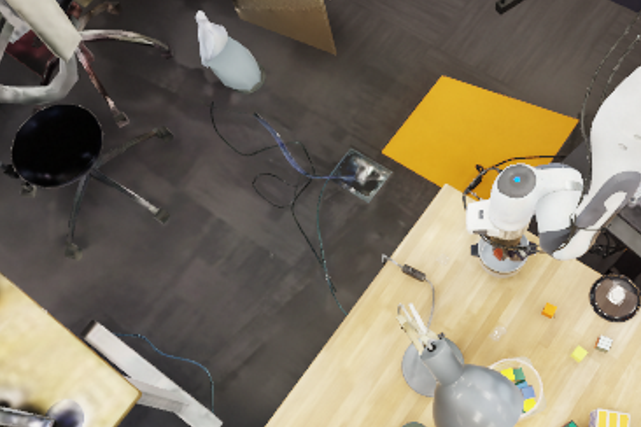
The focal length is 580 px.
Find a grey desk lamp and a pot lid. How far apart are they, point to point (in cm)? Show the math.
Grey desk lamp: at (457, 417), depth ≈ 89.8 cm
Pot lid: at (626, 296), depth ≈ 139.9 cm
Gap in the image plane ≈ 49.6 cm
Depth gap = 139.9 − 89.8 = 50.1 cm
Total distance = √(gap in the image plane² + depth gap²) = √(49.6² + 50.1²) = 70.5 cm
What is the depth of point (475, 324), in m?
1.43
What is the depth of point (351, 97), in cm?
252.7
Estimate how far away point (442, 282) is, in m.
1.47
